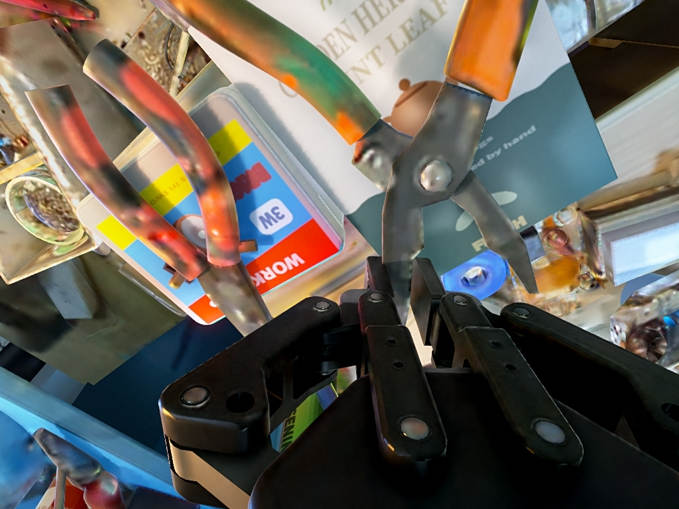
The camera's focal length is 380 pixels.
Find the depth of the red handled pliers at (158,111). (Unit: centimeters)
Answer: 13.4cm
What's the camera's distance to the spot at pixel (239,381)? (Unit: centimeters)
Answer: 8.5cm
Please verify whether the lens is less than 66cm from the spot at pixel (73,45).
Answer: Yes
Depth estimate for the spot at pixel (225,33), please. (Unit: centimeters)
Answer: 10.8cm
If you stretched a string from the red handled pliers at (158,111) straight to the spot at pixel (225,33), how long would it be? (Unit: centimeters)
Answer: 4.2cm
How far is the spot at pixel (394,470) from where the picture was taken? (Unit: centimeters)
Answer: 6.8cm
